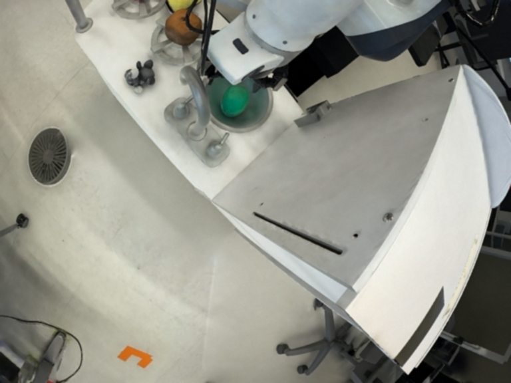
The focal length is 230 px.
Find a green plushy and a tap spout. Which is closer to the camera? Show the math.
Green plushy: pixel (235, 101), depth ≈ 45.4 cm
Tap spout: pixel (189, 75), depth ≈ 26.9 cm
Compare the depths: 26.9 < 45.4
Closer to the camera: tap spout
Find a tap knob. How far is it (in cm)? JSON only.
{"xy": [215, 151], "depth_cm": 40.0}
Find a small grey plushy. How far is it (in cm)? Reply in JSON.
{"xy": [132, 75], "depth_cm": 33.9}
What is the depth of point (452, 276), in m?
0.17
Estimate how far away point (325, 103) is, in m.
0.38
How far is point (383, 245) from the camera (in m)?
0.11
